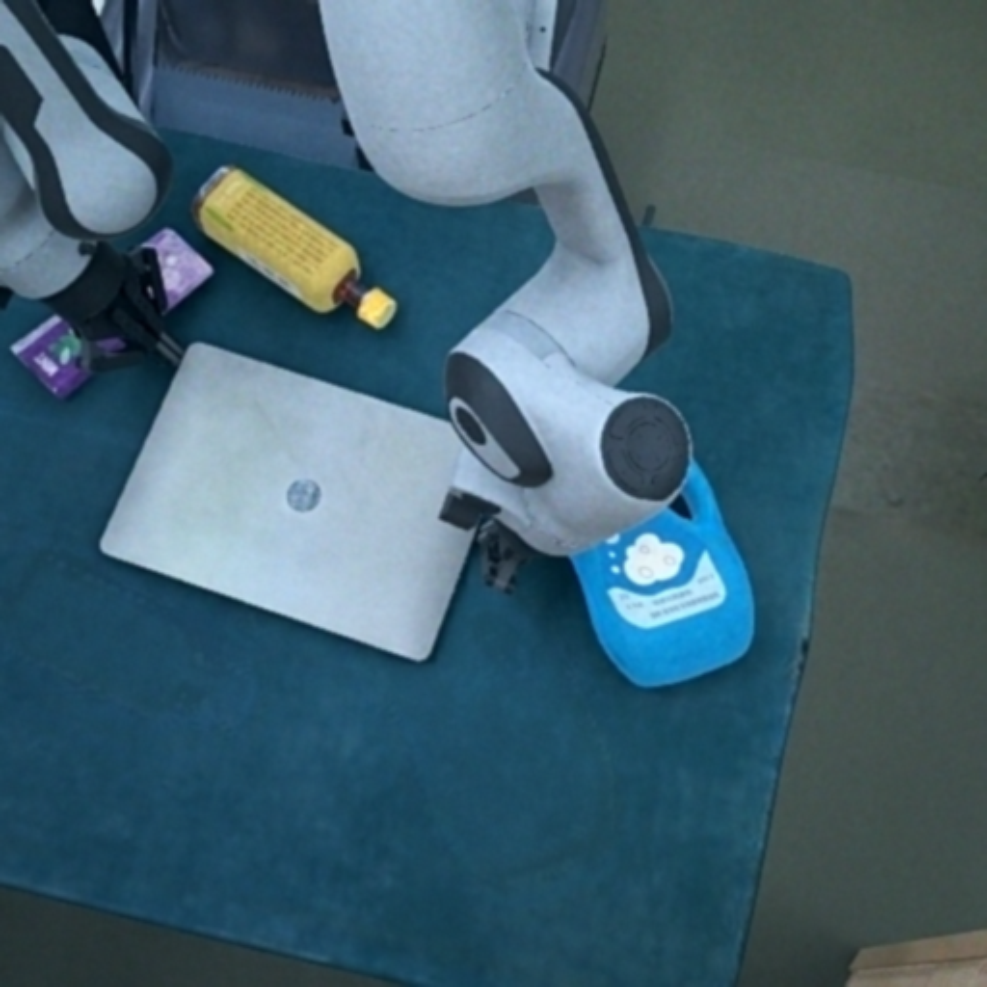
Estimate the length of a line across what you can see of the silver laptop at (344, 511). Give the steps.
Physical size ~ 30.4 cm
Endpoints: (144, 443), (468, 554)
Size in pixels = sqrt((468 - 144)**2 + (554 - 443)**2) = 342 px
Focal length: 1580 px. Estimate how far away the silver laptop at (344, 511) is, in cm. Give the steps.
Distance from the camera = focal length * physical size / size in pixels = 1580 * 30.4 / 342 = 140.4 cm
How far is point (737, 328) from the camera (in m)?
1.44
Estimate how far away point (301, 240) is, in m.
1.41
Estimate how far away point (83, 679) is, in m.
1.34
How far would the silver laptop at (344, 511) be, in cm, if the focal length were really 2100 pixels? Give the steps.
Distance from the camera = focal length * physical size / size in pixels = 2100 * 30.4 / 342 = 186.7 cm
